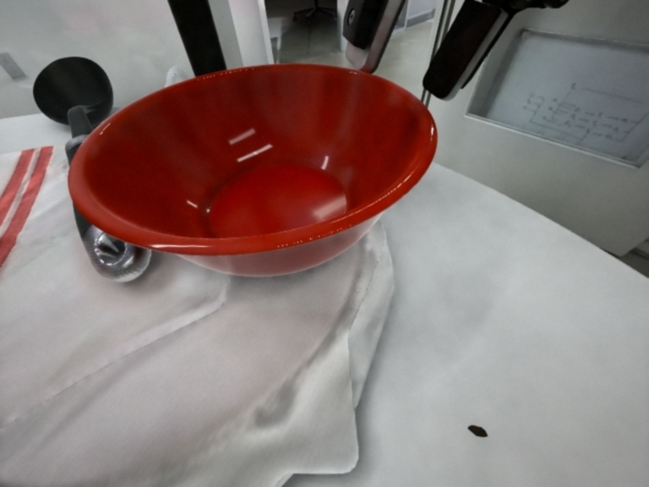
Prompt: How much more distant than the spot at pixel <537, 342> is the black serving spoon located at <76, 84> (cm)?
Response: It's 17.3 centimetres farther away.

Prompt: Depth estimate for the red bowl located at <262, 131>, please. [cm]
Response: Somewhere near 19.2 centimetres.

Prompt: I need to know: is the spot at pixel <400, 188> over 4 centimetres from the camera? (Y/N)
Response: Y

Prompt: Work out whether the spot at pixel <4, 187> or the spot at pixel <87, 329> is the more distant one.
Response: The spot at pixel <4, 187> is the farther one.

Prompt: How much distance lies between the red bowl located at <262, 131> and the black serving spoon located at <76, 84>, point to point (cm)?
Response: ~27.0 centimetres

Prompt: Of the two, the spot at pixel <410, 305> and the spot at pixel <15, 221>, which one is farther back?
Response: The spot at pixel <15, 221>.

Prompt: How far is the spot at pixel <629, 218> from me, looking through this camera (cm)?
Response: It's 92.5 centimetres away.

